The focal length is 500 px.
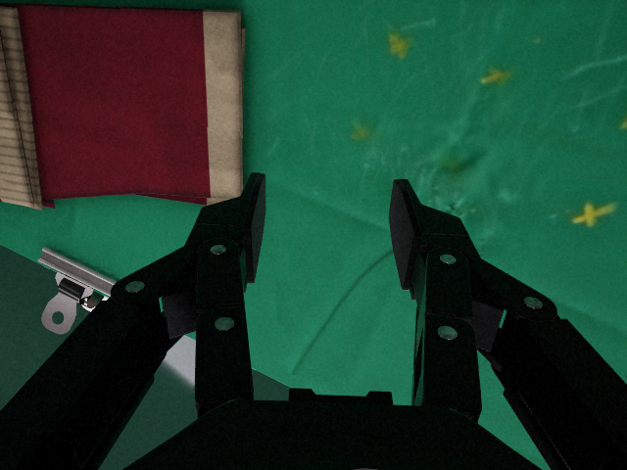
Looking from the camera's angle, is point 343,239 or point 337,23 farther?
point 343,239

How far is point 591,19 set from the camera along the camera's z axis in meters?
0.25

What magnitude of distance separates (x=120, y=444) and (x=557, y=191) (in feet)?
5.58

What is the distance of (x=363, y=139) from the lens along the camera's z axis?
0.31m

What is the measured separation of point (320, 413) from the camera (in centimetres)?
7.9

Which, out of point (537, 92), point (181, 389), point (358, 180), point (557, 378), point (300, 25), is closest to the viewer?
point (557, 378)

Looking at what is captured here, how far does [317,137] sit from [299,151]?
0.052ft

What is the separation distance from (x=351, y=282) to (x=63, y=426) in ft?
0.89

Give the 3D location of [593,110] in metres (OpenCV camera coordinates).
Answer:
(0.150, -0.067, 0.266)

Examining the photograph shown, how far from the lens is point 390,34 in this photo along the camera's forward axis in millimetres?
281

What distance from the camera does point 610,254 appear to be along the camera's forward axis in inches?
11.44

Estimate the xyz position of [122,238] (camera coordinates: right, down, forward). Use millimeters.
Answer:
(-152, 3, 394)

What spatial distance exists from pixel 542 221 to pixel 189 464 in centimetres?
27.5

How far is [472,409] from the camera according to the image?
3.42 inches

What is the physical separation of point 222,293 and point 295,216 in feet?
0.76

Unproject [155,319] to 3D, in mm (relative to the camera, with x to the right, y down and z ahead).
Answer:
(-36, 19, 114)

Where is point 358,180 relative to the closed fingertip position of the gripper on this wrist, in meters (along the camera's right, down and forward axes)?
(0.023, -0.020, 0.144)

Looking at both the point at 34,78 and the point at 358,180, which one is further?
the point at 34,78

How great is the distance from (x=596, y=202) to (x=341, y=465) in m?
0.27

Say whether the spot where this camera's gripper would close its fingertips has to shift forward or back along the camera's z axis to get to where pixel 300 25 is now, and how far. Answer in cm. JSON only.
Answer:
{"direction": "forward", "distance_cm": 11.9}

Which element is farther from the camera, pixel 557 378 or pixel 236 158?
pixel 236 158

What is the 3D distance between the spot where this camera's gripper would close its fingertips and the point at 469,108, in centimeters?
14.9

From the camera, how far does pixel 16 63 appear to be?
34.5 centimetres

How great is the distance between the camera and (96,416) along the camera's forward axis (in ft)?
0.31

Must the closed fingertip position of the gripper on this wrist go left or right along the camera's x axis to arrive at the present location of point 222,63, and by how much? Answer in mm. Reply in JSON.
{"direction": "left", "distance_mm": 61}

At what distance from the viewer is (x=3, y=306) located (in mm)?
1538

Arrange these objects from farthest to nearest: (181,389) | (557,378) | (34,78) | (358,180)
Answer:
(181,389) > (34,78) > (358,180) > (557,378)
